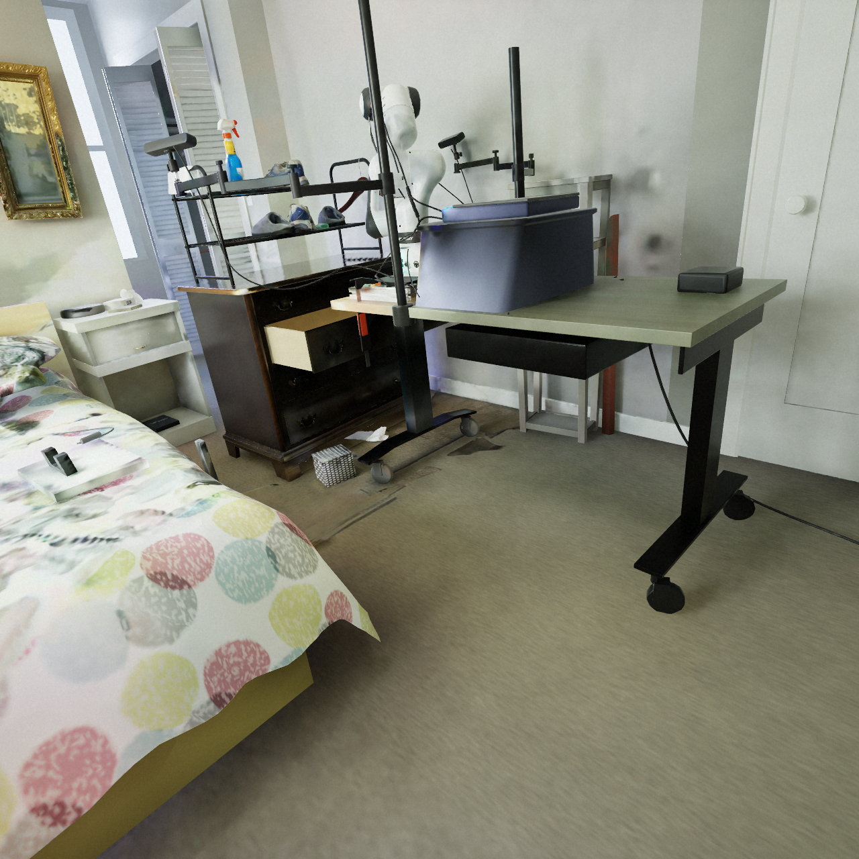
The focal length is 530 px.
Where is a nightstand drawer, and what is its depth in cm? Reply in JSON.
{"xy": [157, 330], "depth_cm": 251.9}
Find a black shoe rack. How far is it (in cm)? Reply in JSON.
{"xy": [225, 244], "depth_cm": 196.6}
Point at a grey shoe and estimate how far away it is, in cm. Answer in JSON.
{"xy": [270, 221], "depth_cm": 212.3}
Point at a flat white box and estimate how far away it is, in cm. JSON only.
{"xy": [91, 467], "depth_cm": 134.5}
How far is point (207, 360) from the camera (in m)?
2.32
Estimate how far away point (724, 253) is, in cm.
182.1
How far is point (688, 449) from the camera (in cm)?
136.5
